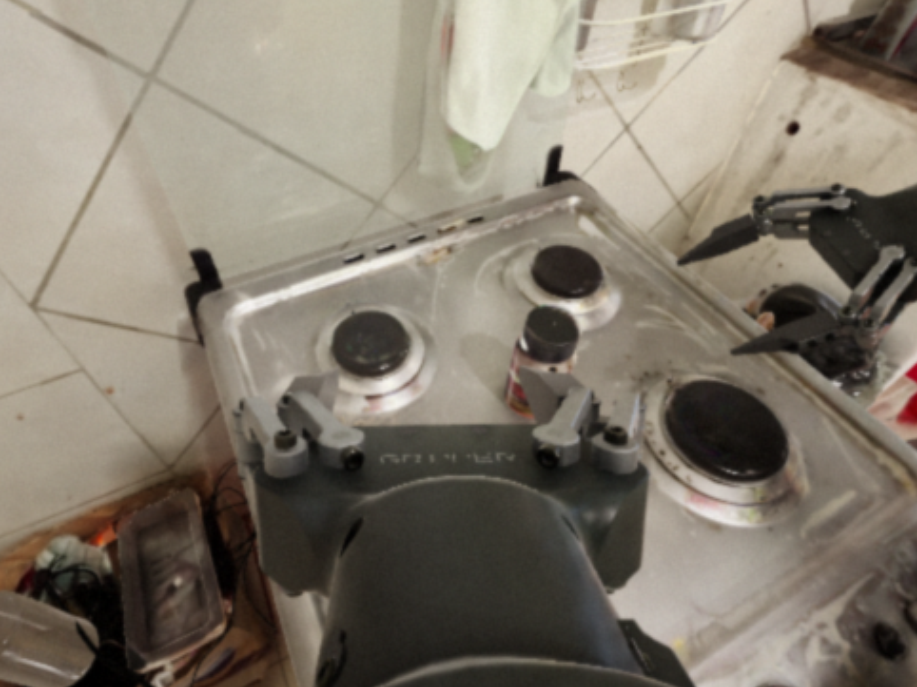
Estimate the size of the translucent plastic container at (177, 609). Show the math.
Real span: about 26.7 cm
Edges: (146, 506), (180, 656)
Span in pixels = sqrt((180 - 146)^2 + (656 - 506)^2) = 154 px
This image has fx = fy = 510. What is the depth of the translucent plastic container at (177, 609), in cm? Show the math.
Distance from the camera = focal length * real span / span in pixels = 510 * 26.7 / 154 = 88.4 cm
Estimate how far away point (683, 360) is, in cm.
49.4
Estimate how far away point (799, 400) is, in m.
0.463
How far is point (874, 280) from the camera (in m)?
0.311
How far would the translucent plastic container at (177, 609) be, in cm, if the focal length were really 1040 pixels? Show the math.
Distance from the camera = focal length * real span / span in pixels = 1040 * 26.7 / 154 = 180.3 cm
